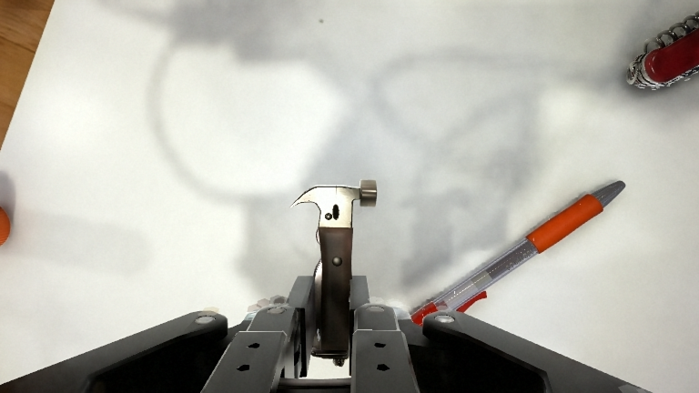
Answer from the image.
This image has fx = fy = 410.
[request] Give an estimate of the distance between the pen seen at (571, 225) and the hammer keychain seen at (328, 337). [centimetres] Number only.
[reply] 14
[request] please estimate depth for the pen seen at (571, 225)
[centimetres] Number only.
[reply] 21
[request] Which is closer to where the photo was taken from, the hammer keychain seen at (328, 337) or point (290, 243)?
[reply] hammer keychain seen at (328, 337)
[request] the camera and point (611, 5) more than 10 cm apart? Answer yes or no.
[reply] Yes
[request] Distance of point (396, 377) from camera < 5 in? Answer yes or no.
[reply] Yes
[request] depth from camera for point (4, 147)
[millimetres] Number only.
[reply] 217
